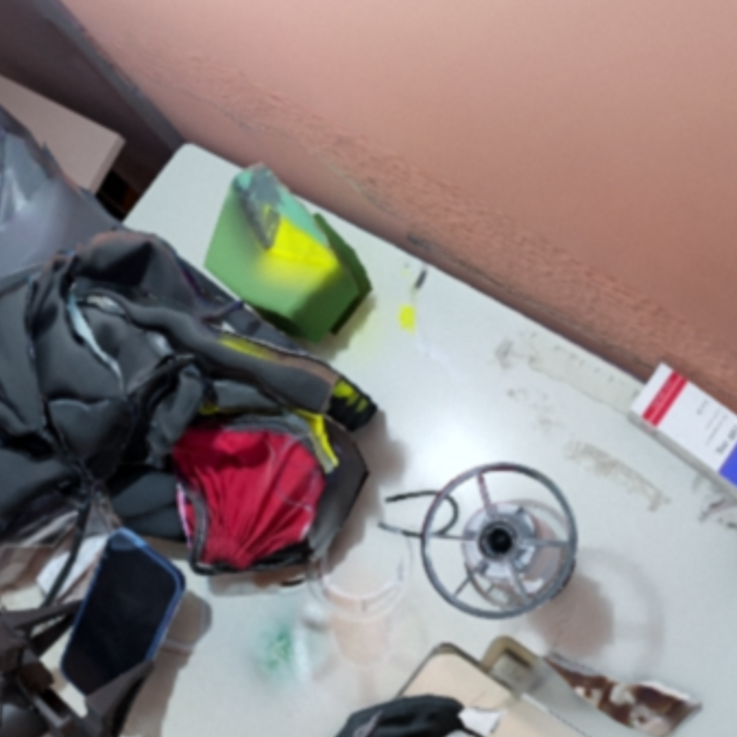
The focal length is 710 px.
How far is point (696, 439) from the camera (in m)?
0.449
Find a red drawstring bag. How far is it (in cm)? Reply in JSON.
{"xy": [286, 513], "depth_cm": 50.5}
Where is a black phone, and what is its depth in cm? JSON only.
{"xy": [107, 629], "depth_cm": 53.4}
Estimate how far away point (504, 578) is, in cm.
36.8
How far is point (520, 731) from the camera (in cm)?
44.1
